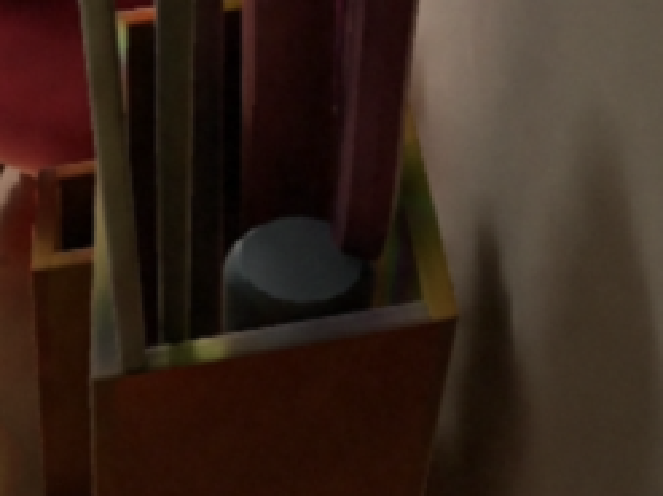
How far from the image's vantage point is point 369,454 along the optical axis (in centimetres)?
17.9

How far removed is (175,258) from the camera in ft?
0.487

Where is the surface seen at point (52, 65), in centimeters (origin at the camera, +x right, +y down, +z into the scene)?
(-5.4, -3.5, 28.1)

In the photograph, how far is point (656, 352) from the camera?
0.393ft

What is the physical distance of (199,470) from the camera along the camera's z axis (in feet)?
0.564

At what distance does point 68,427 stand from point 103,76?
0.149 meters

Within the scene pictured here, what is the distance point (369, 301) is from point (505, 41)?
0.038 metres

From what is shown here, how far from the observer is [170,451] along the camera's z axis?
6.61 inches

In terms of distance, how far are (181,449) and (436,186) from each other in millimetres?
93

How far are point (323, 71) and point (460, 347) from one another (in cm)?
5.0

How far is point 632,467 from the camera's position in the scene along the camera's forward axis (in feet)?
0.416

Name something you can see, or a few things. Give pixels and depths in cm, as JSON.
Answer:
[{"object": "long thin stick", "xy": [116, 186], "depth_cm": 13.7}, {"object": "slender maroon rod", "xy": [374, 108], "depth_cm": 15.9}]

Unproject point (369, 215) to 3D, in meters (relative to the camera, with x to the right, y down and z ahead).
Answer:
(0.004, -0.004, 0.167)

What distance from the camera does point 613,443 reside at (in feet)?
0.436

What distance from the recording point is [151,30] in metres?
0.206
